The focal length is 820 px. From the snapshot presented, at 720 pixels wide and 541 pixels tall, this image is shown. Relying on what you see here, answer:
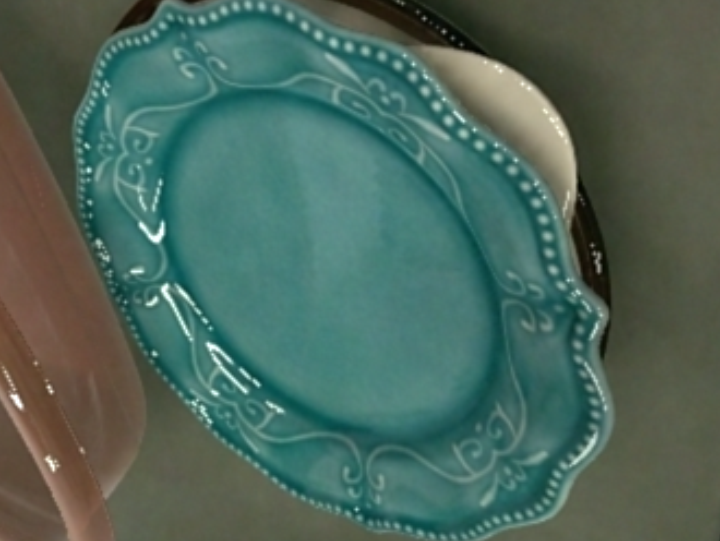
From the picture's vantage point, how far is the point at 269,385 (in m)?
0.338

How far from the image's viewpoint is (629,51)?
231 millimetres

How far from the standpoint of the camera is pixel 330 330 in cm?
30.0

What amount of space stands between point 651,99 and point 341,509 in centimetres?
18.4

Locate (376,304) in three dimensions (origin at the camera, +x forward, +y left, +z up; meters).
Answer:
(0.280, -0.003, -0.011)

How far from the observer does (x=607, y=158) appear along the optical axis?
0.821 ft

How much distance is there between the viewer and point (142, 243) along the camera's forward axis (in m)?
0.323

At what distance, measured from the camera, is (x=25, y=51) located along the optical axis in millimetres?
349

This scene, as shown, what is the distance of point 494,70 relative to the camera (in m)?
0.204

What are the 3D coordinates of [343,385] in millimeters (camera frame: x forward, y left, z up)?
(312, 9, -43)

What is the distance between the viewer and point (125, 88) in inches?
10.68

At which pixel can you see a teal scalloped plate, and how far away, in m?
(470, 363), 0.271 m
